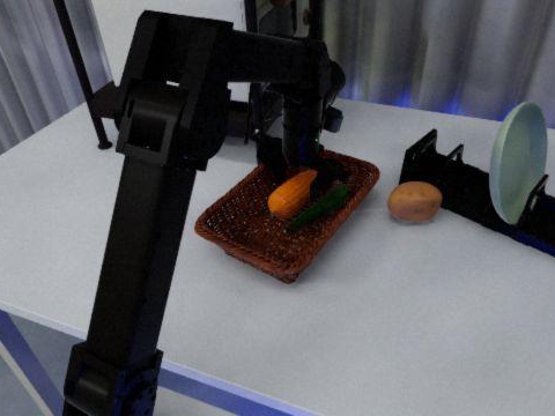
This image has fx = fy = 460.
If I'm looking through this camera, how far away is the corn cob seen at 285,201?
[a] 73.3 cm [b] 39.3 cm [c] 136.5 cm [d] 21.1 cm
[a]
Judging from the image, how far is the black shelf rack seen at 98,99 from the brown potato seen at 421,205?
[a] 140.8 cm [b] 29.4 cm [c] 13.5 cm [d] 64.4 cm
[d]
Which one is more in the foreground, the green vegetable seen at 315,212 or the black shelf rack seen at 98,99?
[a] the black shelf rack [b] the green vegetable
[b]
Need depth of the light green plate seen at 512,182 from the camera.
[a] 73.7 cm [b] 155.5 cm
[a]
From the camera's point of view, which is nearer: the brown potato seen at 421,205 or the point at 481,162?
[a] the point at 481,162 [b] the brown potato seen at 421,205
[b]
